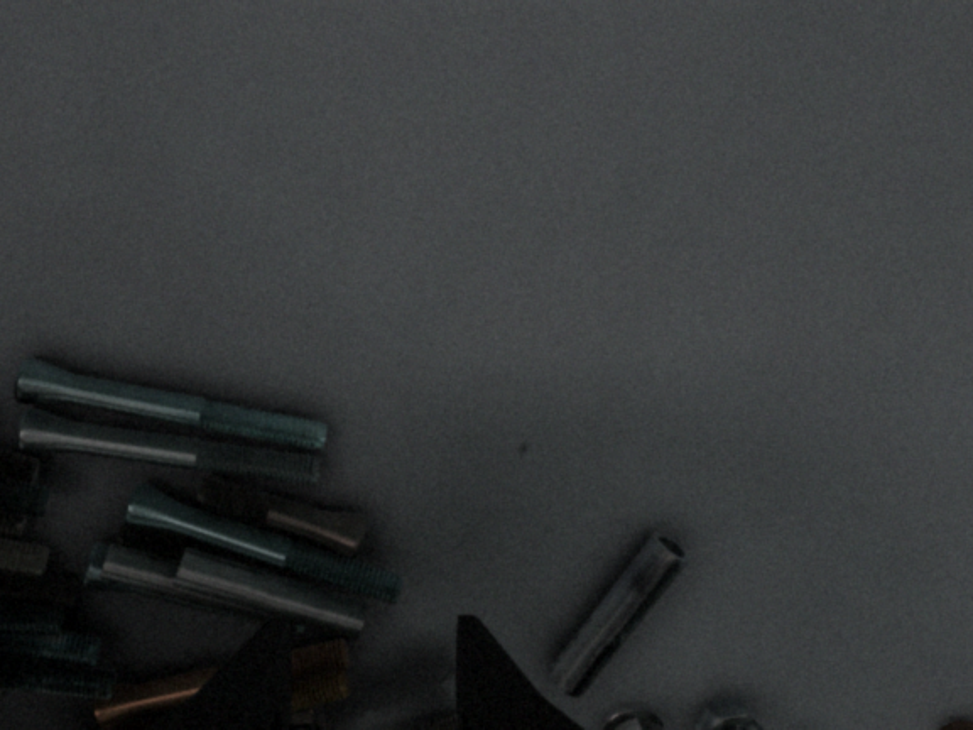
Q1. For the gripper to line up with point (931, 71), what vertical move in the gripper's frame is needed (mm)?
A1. 79 millimeters up.

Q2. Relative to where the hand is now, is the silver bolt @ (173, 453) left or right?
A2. Left.

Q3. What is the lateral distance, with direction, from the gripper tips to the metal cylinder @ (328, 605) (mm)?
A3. 12 millimeters left.

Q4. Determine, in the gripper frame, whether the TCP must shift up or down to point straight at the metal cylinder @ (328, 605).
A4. Down.

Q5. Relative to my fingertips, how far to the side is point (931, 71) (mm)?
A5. 114 millimeters right.

